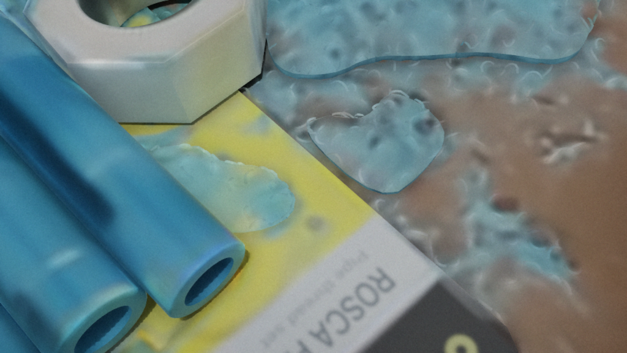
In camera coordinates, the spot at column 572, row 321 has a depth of 12.2 centimeters.
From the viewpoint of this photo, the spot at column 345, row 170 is 14.2 centimeters away.
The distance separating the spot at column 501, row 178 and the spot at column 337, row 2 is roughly 6.6 centimeters.
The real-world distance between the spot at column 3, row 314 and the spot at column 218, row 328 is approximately 4.2 centimeters.
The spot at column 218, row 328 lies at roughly 12.6 centimeters from the camera.
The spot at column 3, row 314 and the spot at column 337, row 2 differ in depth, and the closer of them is the spot at column 3, row 314.
